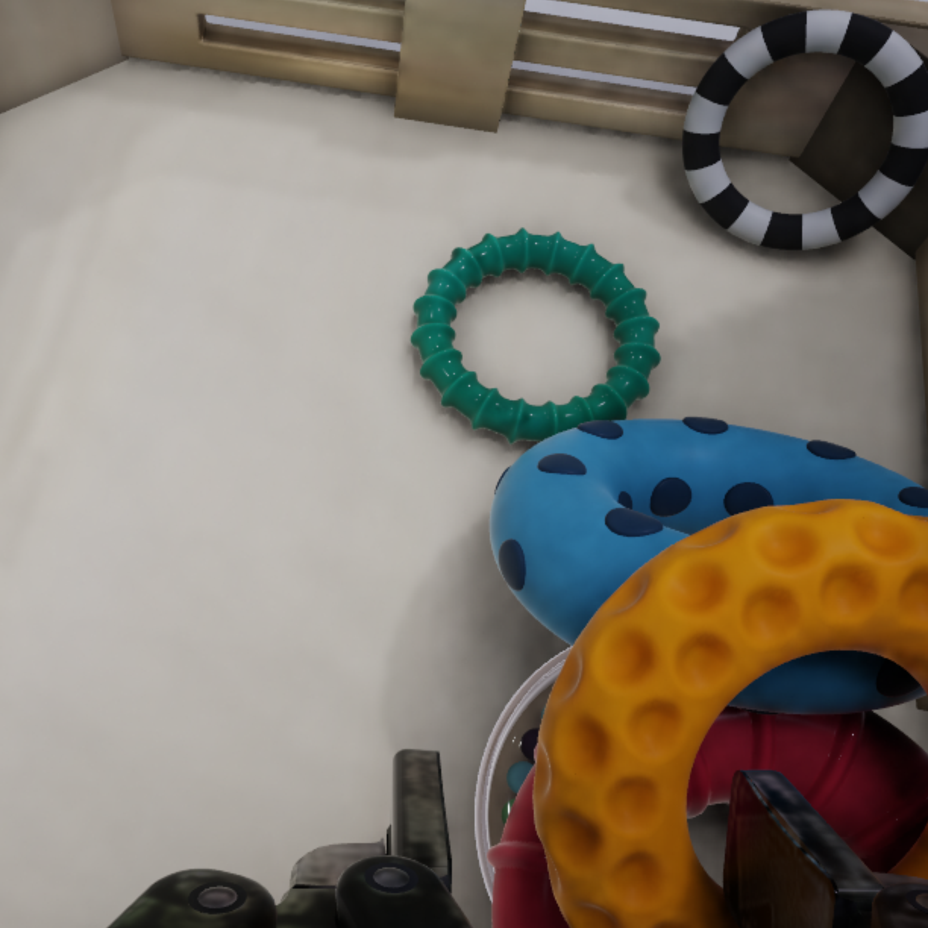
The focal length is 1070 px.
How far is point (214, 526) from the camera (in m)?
0.257
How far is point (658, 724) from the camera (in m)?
0.153
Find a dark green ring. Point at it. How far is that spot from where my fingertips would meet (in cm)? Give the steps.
Where the fingertips would meet: at (576, 812), depth ~ 16.5 cm
Dark green ring: at (501, 417), depth ~ 26.1 cm
Forward = object depth - fingertip depth = 26.1 - 16.5 = 9.6 cm
Right of the fingertips ~ 0.2 cm
Down from the fingertips ~ -6.8 cm
Total distance = sqrt(forward**2 + right**2 + down**2) = sqrt(9.6**2 + 0.2**2 + (-6.8)**2) = 11.8 cm
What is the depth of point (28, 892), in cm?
22.1
